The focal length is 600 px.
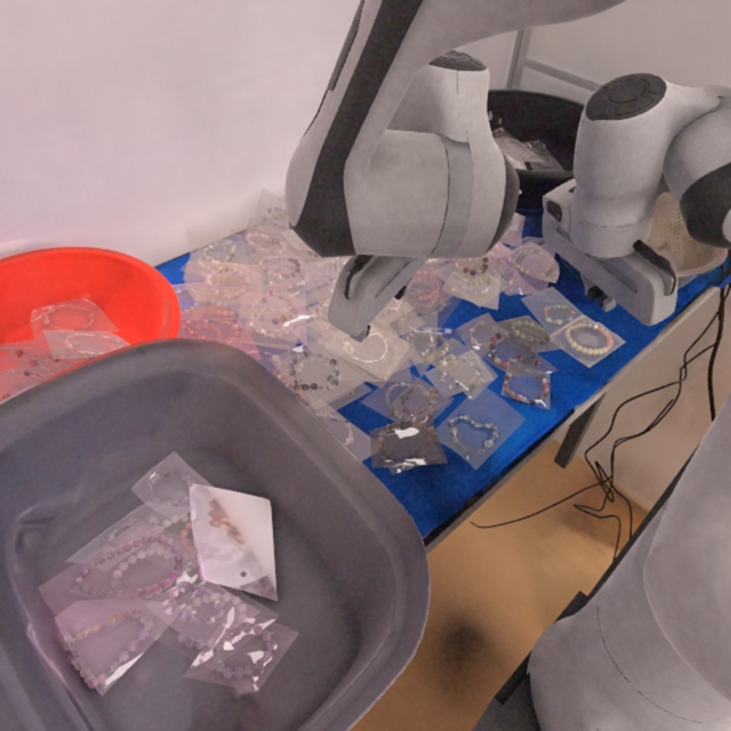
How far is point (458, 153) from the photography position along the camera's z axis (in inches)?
17.63

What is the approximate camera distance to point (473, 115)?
1.526ft

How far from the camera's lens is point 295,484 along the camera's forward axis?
1.938 feet

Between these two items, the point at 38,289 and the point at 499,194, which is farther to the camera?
the point at 38,289

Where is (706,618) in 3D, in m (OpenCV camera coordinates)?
(0.125, 0.093, 0.220)

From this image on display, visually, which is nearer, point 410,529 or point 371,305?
point 410,529

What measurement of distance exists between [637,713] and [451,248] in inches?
13.84

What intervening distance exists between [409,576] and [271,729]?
17.6cm

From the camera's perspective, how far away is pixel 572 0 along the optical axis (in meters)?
0.294

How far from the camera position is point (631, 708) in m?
0.406

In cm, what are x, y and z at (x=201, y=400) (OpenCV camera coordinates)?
(-17.4, 3.7, 63.9)

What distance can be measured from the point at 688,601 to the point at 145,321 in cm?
71.5

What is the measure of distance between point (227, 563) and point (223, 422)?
0.491ft

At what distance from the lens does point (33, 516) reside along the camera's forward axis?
1.895 ft

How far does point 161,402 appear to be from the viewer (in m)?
0.631

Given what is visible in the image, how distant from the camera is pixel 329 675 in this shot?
1.716 feet

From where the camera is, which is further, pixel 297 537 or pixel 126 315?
pixel 126 315
